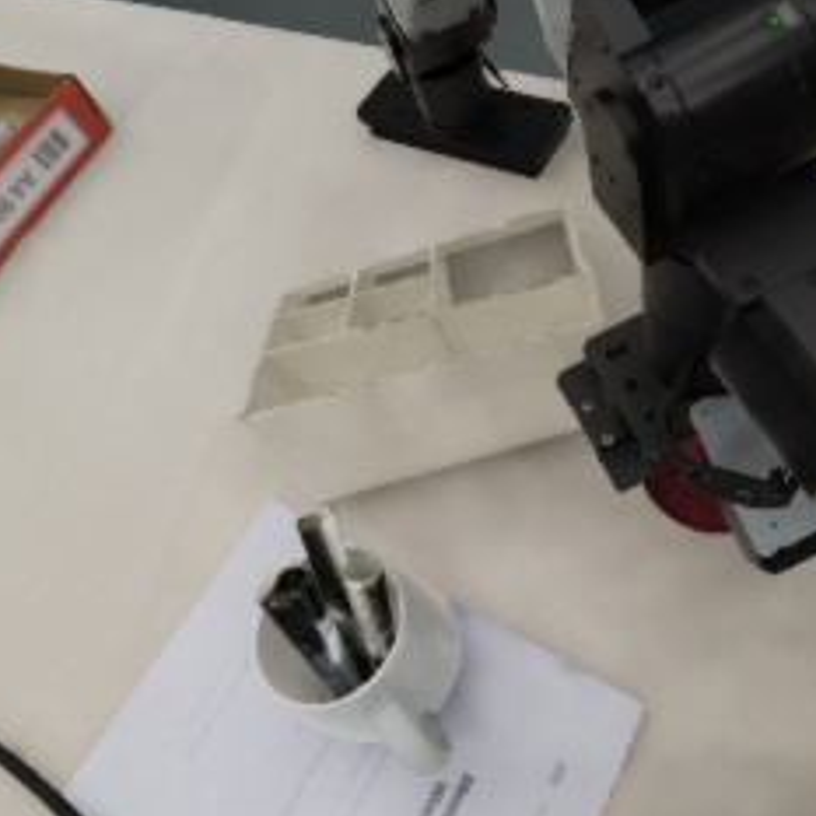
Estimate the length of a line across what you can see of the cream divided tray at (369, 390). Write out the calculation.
True span ~ 24.1 cm
Edge pixels: (238, 421), (601, 306)
Span in pixels = sqrt((601 - 238)**2 + (421 - 306)**2) = 381 px
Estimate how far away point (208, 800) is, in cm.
45.9
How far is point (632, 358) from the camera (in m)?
0.369
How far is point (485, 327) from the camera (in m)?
0.527
